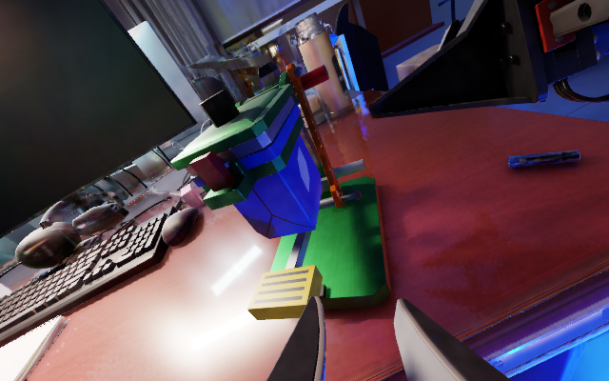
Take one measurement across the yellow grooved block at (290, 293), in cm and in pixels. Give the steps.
Real span ≈ 4.4 cm
Edges: (251, 299), (320, 289)
Span in the image = √((320 - 251)² + (299 - 289)²) = 70 px
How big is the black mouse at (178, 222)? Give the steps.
Real span ≈ 7.4 cm
Edges: (168, 244), (186, 208)
Span in the image = √((186 - 168)² + (244 - 208)²) = 40 px
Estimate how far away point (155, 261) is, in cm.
36.6
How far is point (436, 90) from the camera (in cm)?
13.7
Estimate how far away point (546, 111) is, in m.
1.353
